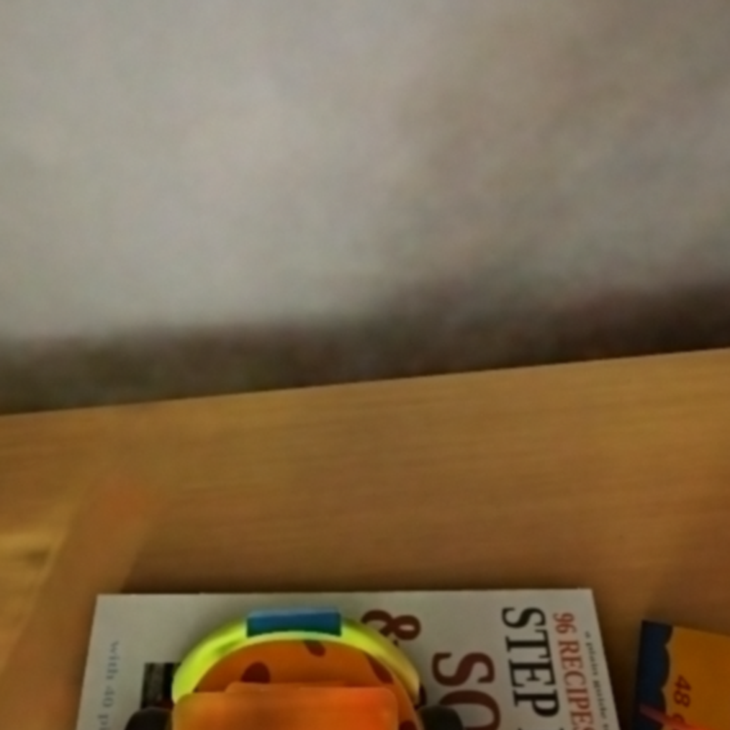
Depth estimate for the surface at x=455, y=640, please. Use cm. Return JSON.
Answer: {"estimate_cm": 15.0}
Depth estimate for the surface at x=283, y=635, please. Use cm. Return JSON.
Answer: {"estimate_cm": 11.8}
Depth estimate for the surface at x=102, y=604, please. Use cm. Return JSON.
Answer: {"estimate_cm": 14.1}
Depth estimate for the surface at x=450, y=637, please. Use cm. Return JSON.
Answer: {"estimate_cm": 15.1}
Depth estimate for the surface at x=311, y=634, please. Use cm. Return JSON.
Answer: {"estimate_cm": 11.9}
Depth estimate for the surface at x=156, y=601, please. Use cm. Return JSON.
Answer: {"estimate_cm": 14.4}
